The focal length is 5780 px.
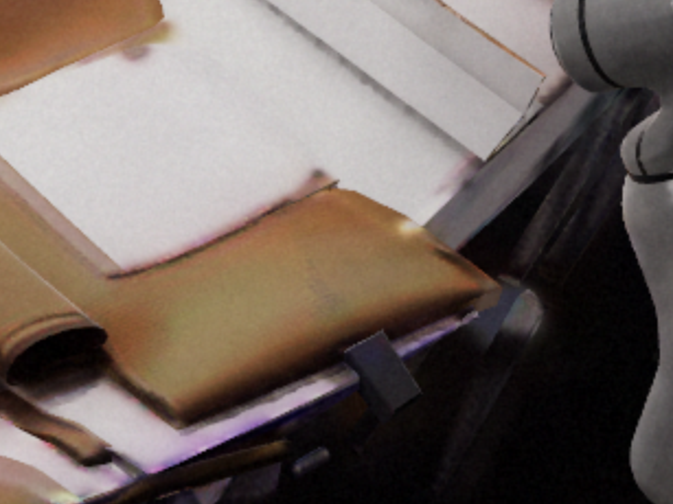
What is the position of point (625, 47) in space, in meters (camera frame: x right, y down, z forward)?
(0.191, -0.136, 3.825)

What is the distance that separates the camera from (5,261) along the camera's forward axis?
13.902ft

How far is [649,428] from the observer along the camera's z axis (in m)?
3.958

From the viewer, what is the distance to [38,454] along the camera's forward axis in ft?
13.655

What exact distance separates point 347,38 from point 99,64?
199 millimetres

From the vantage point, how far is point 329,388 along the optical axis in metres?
4.290

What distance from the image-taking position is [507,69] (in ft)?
14.622

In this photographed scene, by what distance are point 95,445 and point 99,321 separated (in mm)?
139

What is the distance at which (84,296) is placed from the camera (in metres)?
4.297

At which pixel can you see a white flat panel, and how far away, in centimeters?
(411,42), 451.2 centimeters

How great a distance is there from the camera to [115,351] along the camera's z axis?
425.1 centimetres

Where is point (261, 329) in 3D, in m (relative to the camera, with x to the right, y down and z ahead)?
(-0.055, 0.058, 4.289)

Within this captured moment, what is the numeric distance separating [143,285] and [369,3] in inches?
13.67

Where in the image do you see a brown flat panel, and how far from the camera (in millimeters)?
(207, 305), 4301 millimeters

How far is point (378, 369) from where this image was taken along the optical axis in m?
4.310

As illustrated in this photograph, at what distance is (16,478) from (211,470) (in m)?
0.156
